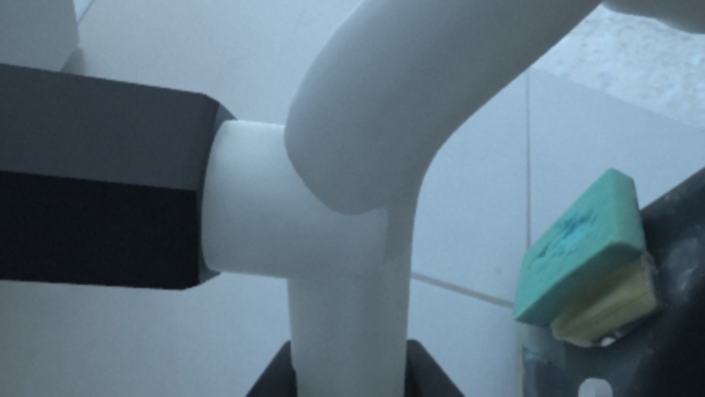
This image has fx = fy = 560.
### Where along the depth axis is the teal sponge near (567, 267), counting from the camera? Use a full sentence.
The camera's distance to the teal sponge near (567, 267) comes out to 39.3 cm.

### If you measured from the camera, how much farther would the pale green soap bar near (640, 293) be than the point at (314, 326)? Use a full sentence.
Seen from the camera, the pale green soap bar near (640, 293) lies further off than the point at (314, 326) by about 28.2 cm.

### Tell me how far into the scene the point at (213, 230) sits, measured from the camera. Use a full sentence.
From where the picture was taken, the point at (213, 230) is about 6.9 cm away.

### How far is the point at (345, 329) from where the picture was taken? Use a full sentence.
The estimated depth of the point at (345, 329) from the camera is 7.8 cm.

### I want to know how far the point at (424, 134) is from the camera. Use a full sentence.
Measured from the camera, the point at (424, 134) is 6.5 cm away.

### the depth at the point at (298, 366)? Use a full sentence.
The camera sees the point at (298, 366) at a depth of 8.7 cm.

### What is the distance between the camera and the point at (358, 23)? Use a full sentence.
The point at (358, 23) appears at a camera distance of 6.4 cm.

